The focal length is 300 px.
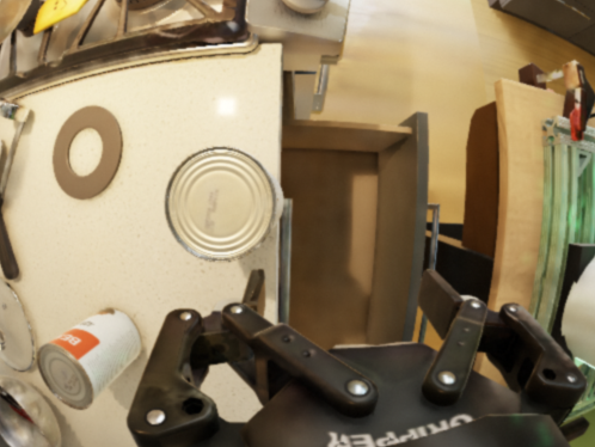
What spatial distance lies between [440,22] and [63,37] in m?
1.47

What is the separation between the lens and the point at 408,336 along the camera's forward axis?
1.744 ft

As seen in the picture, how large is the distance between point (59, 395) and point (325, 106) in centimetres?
120.4

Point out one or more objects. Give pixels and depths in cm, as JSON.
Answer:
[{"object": "food can", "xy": [215, 224], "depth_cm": 19.3}, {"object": "metal mixing bowl", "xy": [26, 435], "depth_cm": 30.4}]

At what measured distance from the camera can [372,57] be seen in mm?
1140

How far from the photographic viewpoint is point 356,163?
2.561ft

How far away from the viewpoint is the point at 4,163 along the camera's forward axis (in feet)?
0.97

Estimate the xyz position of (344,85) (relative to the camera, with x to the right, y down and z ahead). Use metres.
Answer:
(0.195, -0.566, 1.153)

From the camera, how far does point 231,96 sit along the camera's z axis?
0.955ft

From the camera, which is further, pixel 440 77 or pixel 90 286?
pixel 440 77

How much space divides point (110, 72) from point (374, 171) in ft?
2.15

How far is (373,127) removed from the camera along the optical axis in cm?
52.6

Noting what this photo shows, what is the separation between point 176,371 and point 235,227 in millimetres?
125

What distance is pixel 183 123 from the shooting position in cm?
29.3

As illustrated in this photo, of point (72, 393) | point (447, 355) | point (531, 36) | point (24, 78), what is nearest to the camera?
point (447, 355)

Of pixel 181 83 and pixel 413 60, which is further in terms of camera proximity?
pixel 413 60

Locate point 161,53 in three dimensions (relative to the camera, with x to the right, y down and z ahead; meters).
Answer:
(-0.145, -0.187, 0.273)

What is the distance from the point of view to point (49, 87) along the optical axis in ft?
0.93
